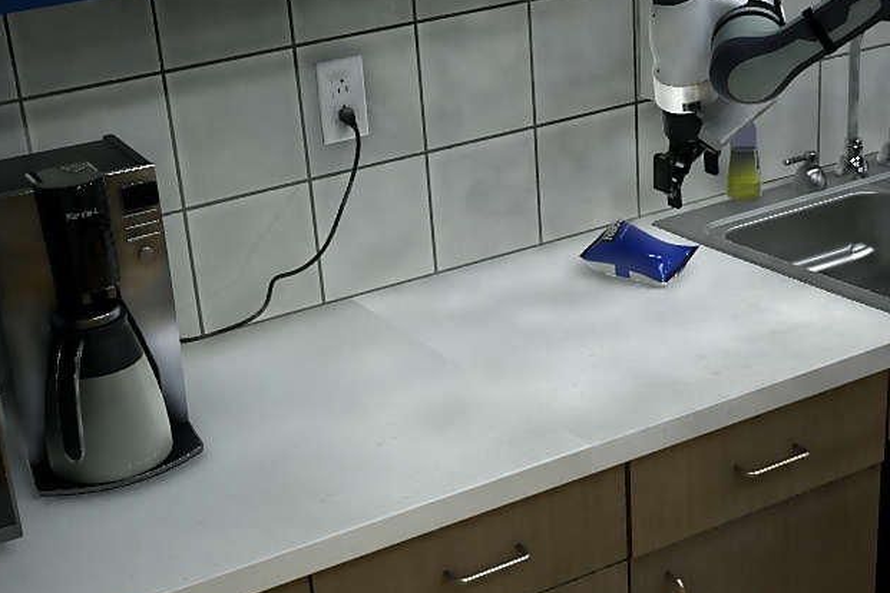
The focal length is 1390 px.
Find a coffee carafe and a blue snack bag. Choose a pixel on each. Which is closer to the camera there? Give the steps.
Coffee carafe: at (95, 350), depth ≈ 162.4 cm
Blue snack bag: at (654, 258), depth ≈ 209.0 cm
Compare the depths: 162.4 < 209.0
Closer to the camera: coffee carafe
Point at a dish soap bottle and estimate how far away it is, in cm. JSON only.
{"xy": [740, 169], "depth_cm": 239.8}
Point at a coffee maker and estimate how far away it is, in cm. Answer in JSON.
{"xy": [52, 259], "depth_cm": 162.4}
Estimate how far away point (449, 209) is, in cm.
221.4
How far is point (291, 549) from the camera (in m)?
1.500
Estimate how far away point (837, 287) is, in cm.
201.1
